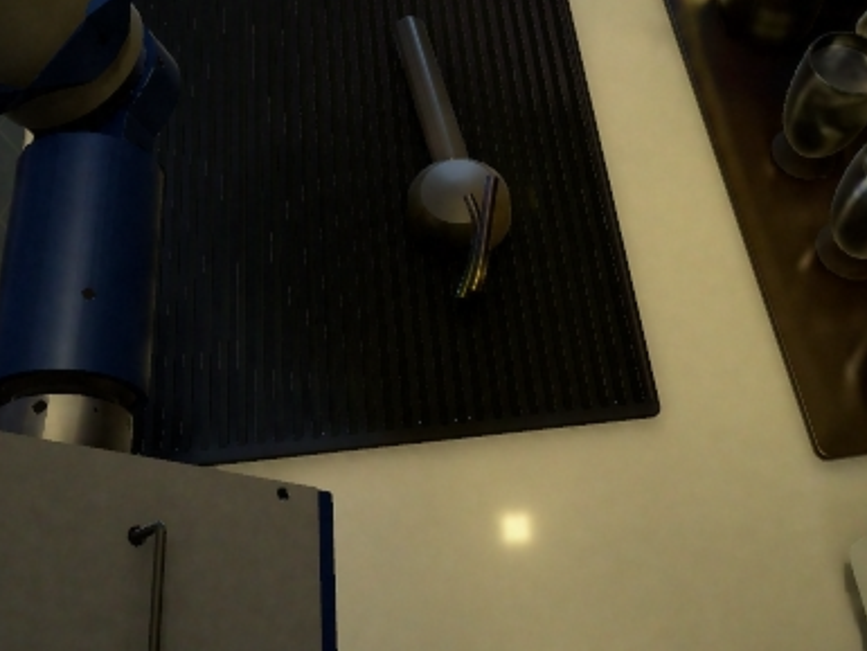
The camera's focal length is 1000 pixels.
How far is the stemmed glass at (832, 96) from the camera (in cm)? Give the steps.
Actual size ~ 11.3 cm
Endpoints: (792, 177), (862, 36)
Size in pixels = sqrt((862 - 792)**2 + (177 - 36)**2) = 157 px
Depth = focal length * actual size / size in pixels = 1000 * 11.3 / 157 = 72.0 cm
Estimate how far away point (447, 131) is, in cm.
71.2
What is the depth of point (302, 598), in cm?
28.6
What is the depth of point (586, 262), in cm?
69.3
